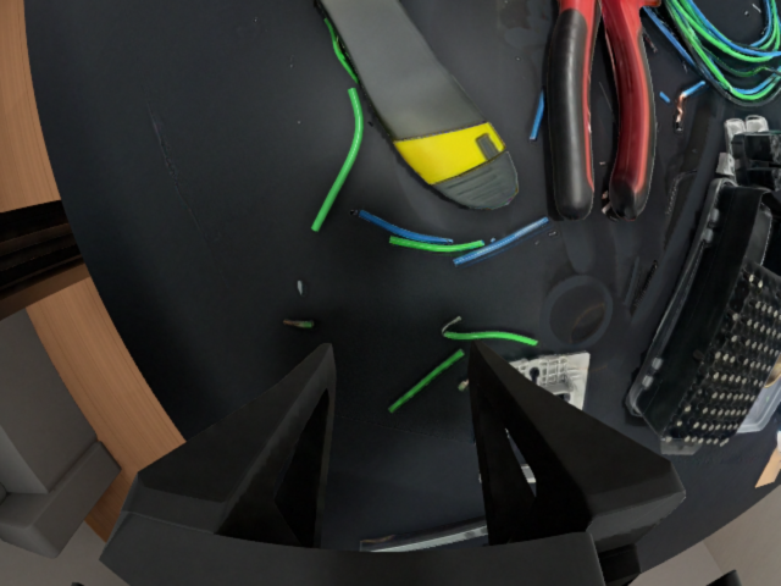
- jaw tips to the screwdriver bit case at (x=708, y=211) forward along the gripper's axis: 0.07 meters.
- the combination pliers at (x=574, y=116) distance from fingertips: 0.12 meters.
- tool tip to the green wire offcut at (x=460, y=353) along axis: 0.06 meters.
- the screwdriver bit case at (x=708, y=211) lateral offset from jaws: Right: 0.18 meters.
- the spot at pixel (x=332, y=126) along-axis offset from fingertips: 0.09 meters.
- the spot at pixel (x=654, y=254) distance from fingertips: 0.16 meters.
